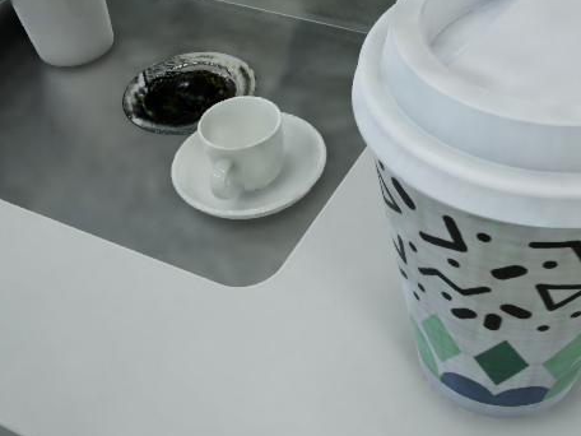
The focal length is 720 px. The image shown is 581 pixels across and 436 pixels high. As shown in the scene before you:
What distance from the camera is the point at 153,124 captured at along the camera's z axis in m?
0.647

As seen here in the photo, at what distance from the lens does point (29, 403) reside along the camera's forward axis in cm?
26.1

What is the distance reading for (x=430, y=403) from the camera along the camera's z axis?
0.790ft

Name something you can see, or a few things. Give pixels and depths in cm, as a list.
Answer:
- patterned paper cup (523, 323): 18.0 cm
- white plastic cup lid (523, 129): 13.9 cm
- white teacup (235, 137): 58.1 cm

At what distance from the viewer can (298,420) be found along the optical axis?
9.56 inches

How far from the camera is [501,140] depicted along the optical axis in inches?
5.59

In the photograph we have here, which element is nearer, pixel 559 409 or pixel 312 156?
pixel 559 409

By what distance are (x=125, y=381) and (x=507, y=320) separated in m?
0.144

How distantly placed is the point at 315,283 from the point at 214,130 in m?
0.305

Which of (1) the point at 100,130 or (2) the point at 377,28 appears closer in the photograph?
(2) the point at 377,28

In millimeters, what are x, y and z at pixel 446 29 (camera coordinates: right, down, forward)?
(39, -47, 181)

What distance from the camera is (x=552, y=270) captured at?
16.0 cm

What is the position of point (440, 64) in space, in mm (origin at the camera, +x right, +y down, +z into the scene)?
(31, -32, 152)

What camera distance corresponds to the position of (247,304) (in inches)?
11.02

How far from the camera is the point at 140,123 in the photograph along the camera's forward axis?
25.57 inches

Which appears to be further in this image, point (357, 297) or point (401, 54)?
point (357, 297)

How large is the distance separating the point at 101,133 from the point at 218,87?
4.68 inches

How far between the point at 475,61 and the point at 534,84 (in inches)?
0.55
